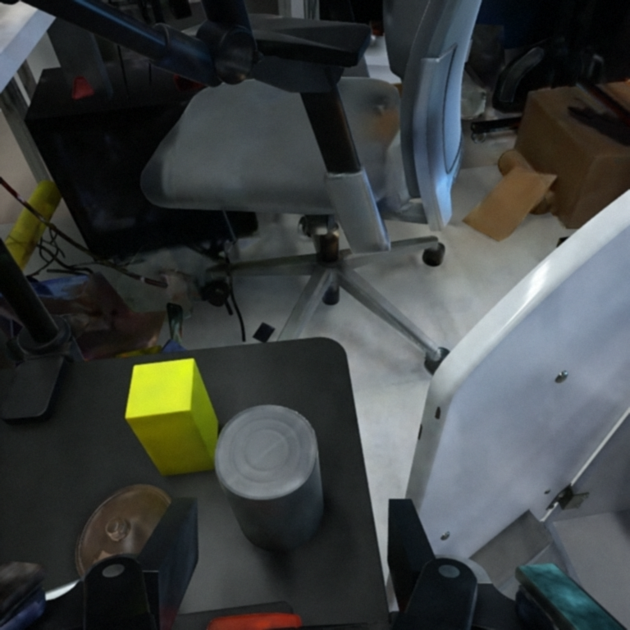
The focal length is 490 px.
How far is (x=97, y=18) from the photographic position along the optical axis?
0.828 feet

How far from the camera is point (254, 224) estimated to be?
1.47 metres

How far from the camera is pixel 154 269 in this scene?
1.38m

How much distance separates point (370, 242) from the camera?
0.82 m

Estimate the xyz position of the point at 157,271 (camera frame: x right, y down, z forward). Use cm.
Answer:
(-43.6, -12.2, 137.1)

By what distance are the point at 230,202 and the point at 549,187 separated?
3.827 feet

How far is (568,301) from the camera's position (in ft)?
0.54

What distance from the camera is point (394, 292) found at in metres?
1.36

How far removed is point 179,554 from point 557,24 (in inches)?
76.33

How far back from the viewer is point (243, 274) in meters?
1.29

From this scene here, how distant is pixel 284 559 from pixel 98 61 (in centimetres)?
127.2

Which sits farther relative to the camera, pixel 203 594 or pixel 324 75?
pixel 324 75

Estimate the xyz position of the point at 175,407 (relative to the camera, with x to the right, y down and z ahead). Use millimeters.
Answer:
(-64, 42, 224)

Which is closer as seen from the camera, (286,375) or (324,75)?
(286,375)

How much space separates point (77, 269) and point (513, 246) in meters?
1.30

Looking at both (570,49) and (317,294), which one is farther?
(570,49)

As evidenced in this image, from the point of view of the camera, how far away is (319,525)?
0.803 ft
